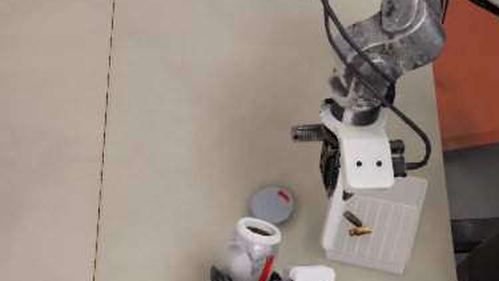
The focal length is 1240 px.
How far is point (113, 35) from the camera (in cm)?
155.6
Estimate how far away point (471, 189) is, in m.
2.343
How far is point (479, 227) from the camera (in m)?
2.159
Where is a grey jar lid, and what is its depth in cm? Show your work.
Pixel: (264, 204)
Edge pixels: (253, 197), (293, 214)
Apparent size = sqrt((293 - 253)^2 + (214 - 197)^2) = 43 px
Actual size: about 5.1 cm
Distance from the camera = focal length * actual size / apparent size = 1240 * 5.1 / 43 = 147.1 cm
